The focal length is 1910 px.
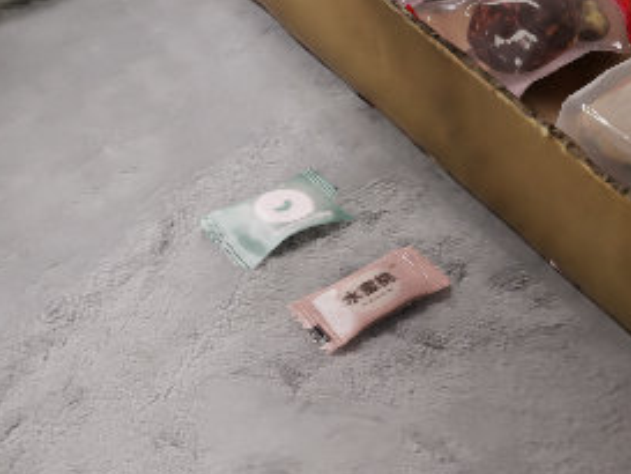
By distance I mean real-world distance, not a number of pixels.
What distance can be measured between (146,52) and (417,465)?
20.6cm

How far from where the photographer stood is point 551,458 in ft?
1.855

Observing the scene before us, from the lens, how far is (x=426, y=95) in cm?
62.5

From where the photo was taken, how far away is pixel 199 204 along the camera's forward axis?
635 millimetres

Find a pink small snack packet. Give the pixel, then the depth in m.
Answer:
[364, 301], 0.601 m

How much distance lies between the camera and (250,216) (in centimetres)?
62.7

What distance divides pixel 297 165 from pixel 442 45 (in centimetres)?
8.1

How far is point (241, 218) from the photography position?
0.627 m

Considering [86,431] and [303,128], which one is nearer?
[86,431]

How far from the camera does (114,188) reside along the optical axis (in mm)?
641

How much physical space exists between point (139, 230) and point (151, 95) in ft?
0.221

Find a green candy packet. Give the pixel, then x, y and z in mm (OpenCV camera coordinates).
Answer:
(260,218), at (-18, -6, 626)

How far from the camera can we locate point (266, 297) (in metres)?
0.608

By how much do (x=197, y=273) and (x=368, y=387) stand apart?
7.1 cm

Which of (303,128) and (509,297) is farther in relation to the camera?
(303,128)

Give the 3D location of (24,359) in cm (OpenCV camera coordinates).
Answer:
(-8.9, 3.8, 58.9)

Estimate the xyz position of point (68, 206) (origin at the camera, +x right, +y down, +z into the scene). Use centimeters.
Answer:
(-8.2, -1.0, 63.5)

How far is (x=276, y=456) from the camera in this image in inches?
22.22

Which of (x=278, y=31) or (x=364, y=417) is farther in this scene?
(x=278, y=31)
